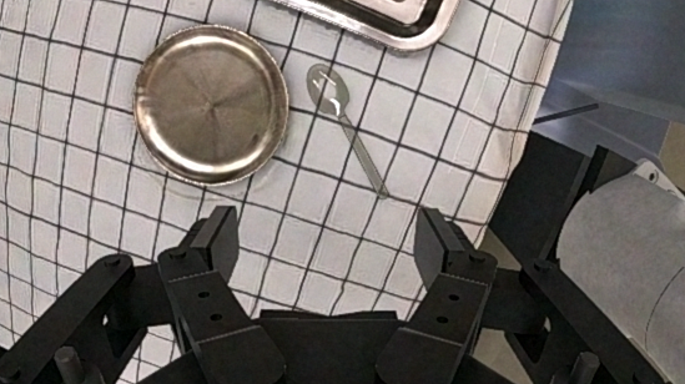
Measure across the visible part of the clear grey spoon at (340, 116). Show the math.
True span ≈ 13.3 cm
Endpoints: (314, 64), (382, 199)
Span in the image = √((382 − 314)² + (199 − 64)²) = 151 px
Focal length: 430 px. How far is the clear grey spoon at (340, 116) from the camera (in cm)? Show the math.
Distance from the camera = focal length × true span ÷ span in the image = 430 × 13.3 ÷ 151 = 37.9 cm
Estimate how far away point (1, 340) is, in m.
0.461
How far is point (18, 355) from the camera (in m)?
0.069
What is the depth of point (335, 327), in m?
0.088
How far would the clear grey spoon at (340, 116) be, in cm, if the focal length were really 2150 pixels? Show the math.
Distance from the camera = focal length × true span ÷ span in the image = 2150 × 13.3 ÷ 151 = 189.4 cm
